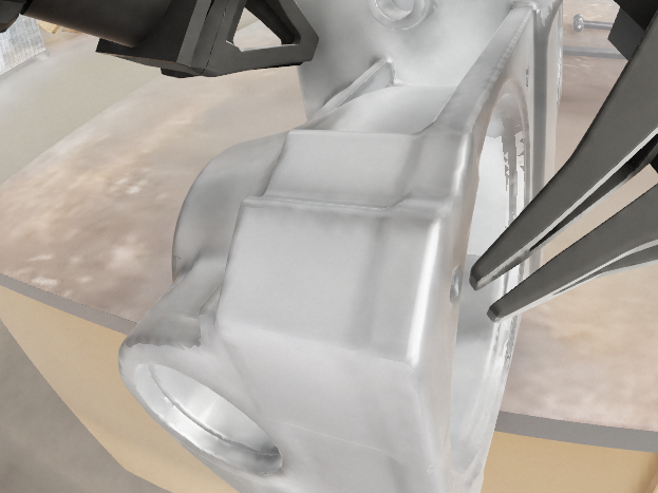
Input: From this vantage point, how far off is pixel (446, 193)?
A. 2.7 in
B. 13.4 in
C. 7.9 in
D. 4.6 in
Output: D. 4.6 in
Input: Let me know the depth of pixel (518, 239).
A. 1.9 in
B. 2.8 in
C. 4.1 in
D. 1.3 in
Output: C. 4.1 in
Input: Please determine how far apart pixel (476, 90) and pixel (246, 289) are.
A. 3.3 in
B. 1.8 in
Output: A. 3.3 in
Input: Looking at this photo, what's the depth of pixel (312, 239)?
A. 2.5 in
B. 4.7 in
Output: B. 4.7 in
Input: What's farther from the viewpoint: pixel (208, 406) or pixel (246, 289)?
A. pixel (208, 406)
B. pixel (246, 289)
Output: A. pixel (208, 406)
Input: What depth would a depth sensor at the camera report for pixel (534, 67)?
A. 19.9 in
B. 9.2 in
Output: B. 9.2 in
